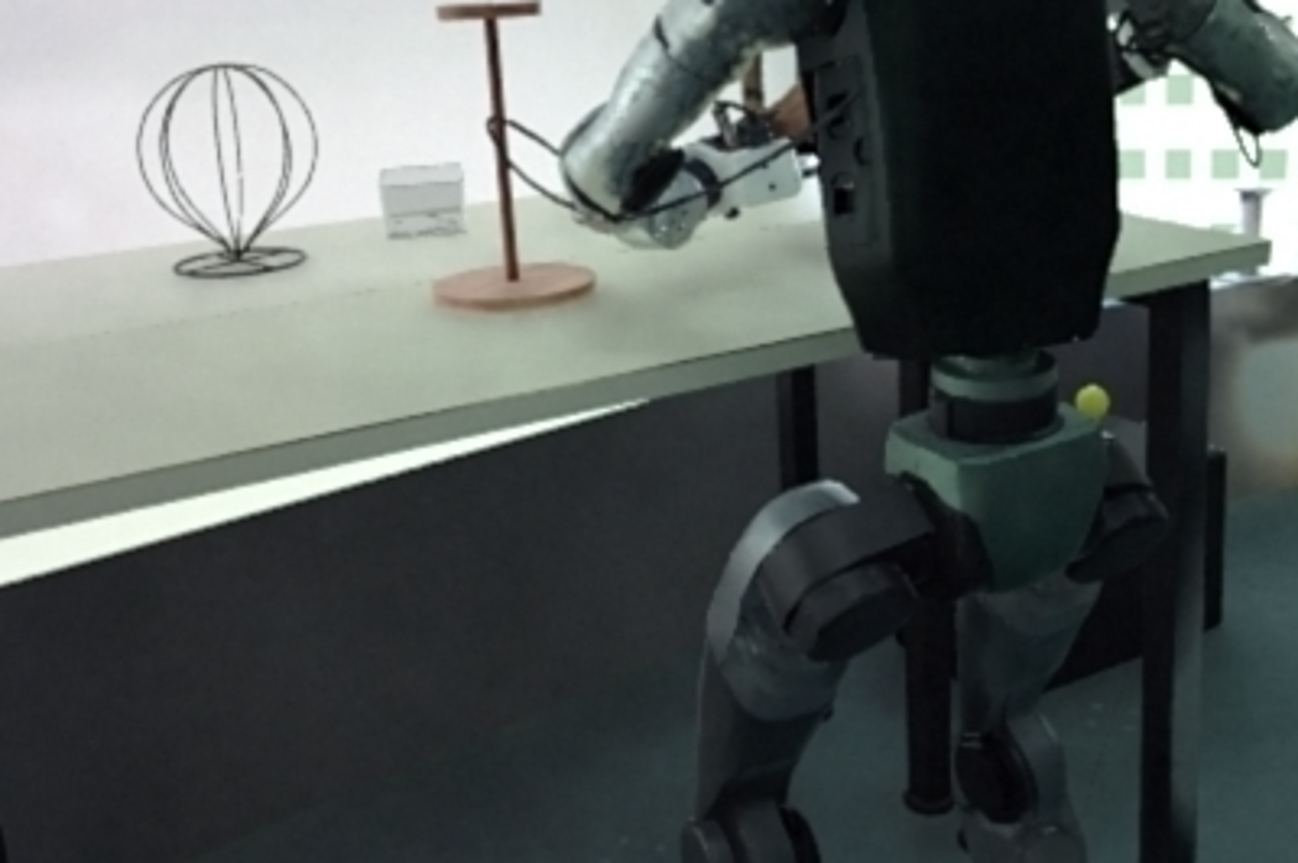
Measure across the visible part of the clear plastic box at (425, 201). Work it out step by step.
Actual span ≈ 8.8 cm
Endpoints: (380, 205), (463, 198)
Span in the image = √((463 - 380)² + (205 - 198)²) = 83 px
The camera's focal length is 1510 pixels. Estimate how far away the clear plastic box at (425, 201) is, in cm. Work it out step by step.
Depth = focal length × actual span / span in the image = 1510 × 8.8 / 83 = 160.1 cm
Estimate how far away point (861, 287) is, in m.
0.994
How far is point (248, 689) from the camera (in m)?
1.890
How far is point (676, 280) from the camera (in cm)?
137.2
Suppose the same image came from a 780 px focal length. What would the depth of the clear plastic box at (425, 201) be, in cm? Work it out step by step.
Depth = focal length × actual span / span in the image = 780 × 8.8 / 83 = 82.7 cm
